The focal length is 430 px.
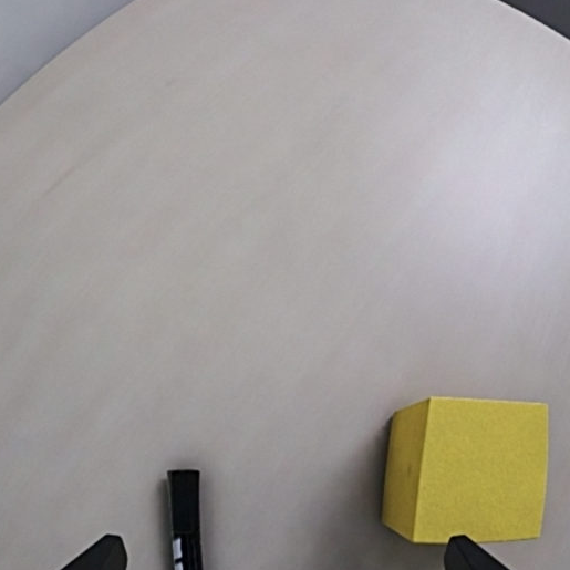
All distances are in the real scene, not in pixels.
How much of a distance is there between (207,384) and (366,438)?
0.294 feet

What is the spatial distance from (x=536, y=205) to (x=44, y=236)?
344 mm

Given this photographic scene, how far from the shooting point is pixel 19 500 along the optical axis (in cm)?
19.3

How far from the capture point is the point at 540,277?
0.249 metres

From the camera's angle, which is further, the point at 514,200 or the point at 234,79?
the point at 234,79

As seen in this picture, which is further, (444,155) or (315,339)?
(444,155)

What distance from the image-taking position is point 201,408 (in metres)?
0.217

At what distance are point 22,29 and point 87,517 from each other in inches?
15.42

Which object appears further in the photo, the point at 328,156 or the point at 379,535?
the point at 328,156

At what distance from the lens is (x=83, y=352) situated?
22.9 centimetres

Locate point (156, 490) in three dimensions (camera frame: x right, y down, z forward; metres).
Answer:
(-0.068, 0.107, 0.200)

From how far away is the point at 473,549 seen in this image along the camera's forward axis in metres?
0.084

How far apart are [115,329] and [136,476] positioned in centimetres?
8.4

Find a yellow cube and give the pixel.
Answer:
(463,470)

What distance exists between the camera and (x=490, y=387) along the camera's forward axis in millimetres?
221

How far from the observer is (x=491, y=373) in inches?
8.84

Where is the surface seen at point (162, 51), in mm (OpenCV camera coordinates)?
(-108, -208, 332)

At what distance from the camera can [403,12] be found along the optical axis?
361 millimetres
